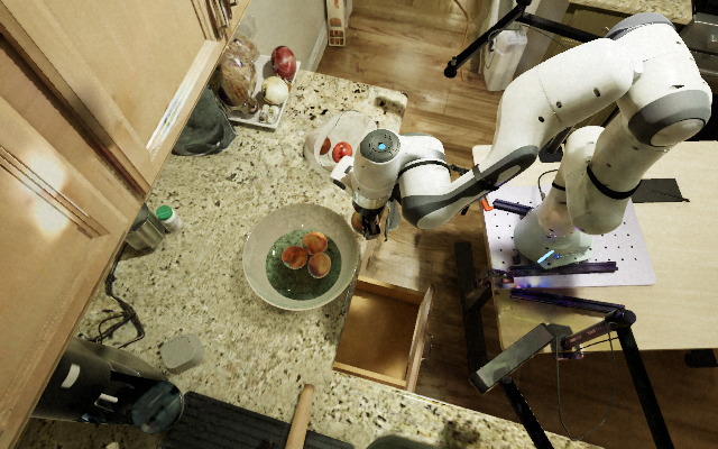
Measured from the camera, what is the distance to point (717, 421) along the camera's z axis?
6.315 feet

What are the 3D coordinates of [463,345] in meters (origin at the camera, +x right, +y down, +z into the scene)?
(0.471, 0.542, 2.043)

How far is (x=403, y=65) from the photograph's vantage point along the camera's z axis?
2740mm

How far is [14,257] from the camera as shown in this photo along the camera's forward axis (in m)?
0.53

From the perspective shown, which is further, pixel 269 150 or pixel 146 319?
pixel 269 150

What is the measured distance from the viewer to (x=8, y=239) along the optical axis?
20.18 inches

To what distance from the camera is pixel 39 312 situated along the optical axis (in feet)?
1.93

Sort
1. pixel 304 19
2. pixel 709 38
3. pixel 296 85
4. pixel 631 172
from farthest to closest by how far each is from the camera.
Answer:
1. pixel 304 19
2. pixel 709 38
3. pixel 296 85
4. pixel 631 172

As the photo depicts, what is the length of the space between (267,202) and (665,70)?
97.4 centimetres

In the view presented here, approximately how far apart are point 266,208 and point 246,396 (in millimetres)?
505

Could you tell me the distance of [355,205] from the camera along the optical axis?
3.211 feet

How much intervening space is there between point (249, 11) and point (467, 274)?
1.41 m

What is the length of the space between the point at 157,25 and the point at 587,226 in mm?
870

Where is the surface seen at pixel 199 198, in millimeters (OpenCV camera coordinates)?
(-461, -76, 1310)

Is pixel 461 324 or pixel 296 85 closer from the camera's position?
pixel 296 85

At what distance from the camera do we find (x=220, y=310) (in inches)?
46.17

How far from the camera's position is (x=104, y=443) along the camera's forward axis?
1038mm
